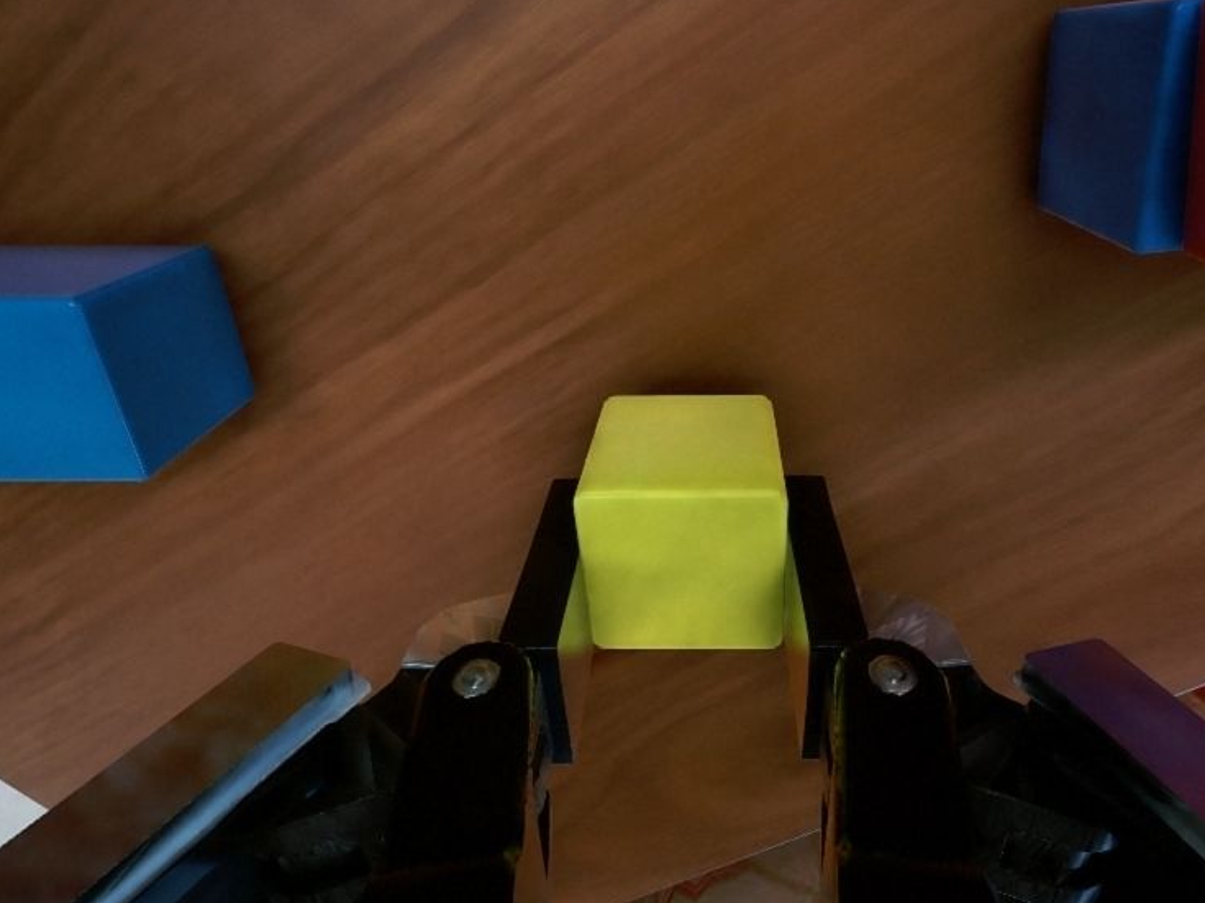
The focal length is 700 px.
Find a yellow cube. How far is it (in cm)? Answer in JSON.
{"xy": [676, 467], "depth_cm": 9.7}
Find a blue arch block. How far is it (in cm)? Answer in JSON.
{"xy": [1100, 189], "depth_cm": 9.4}
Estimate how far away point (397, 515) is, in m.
0.142
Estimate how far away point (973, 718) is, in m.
0.076
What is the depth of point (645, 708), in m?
0.165
